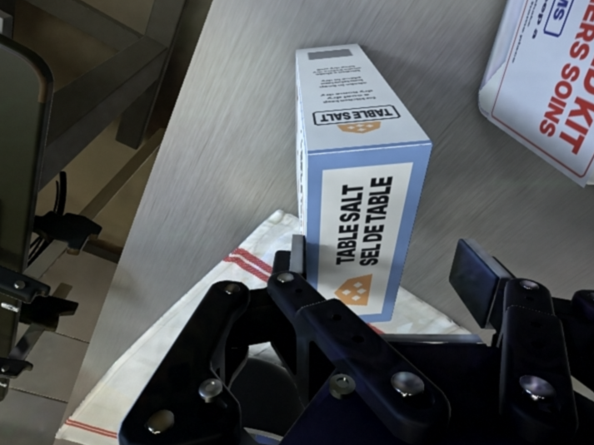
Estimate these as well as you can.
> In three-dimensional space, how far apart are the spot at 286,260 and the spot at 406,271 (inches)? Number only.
11.2
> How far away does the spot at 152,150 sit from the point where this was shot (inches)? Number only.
22.5
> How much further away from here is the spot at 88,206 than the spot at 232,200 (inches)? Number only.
3.4
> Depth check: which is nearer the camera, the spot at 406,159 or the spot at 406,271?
spot at 406,159
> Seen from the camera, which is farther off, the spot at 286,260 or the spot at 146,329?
spot at 146,329
